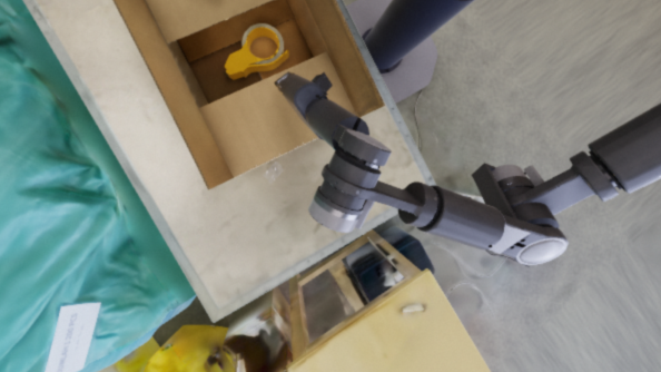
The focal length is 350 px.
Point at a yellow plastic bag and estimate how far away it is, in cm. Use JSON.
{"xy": [179, 370], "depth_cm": 125.6}
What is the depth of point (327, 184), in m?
0.377
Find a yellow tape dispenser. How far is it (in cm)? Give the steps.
Position in the image: (240, 57)
Edges: (224, 66), (282, 37)
Apparent span = sqrt((282 - 224)^2 + (66 - 37)^2) = 65 px
Actual span: about 14.9 cm
Depth = focal length * actual span / apparent span = 350 * 14.9 / 65 = 80.2 cm
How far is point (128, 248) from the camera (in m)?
0.940
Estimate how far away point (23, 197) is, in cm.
64.1
